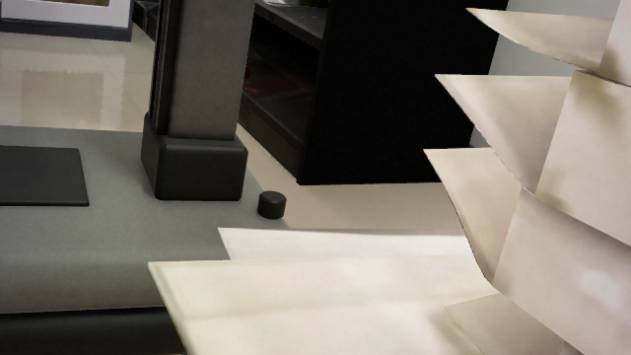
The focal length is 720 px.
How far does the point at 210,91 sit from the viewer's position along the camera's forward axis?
1005 mm

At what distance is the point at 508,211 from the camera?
271mm

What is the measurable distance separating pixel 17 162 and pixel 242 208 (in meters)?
0.331

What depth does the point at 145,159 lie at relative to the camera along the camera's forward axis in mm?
1092

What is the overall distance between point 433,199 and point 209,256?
3.112 feet

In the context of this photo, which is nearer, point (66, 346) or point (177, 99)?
point (66, 346)

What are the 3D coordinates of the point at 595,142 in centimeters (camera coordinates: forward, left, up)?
(19.9, -7.8, 1.0)

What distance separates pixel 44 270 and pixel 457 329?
0.661m

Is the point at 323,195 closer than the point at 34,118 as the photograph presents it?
Yes

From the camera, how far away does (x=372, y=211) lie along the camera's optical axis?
5.321 ft

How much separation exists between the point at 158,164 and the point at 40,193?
6.24 inches

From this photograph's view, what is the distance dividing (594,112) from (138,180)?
0.932m

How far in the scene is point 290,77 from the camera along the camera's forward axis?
225.5 cm

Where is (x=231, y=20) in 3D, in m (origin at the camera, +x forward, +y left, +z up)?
(0.975, 0.115, 0.214)

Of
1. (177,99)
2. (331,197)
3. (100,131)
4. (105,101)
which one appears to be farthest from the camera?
(105,101)

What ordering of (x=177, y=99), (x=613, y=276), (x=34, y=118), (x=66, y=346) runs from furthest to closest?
(x=34, y=118), (x=177, y=99), (x=66, y=346), (x=613, y=276)

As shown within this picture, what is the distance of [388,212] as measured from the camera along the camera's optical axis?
1634mm

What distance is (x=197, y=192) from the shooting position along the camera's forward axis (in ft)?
3.378

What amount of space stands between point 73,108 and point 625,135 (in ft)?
6.109

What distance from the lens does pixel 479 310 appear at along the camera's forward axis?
0.293m

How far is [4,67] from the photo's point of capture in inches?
83.72

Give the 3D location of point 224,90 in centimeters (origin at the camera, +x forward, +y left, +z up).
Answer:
(101.2, 12.9, 12.3)

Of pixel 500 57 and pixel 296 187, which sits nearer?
pixel 296 187
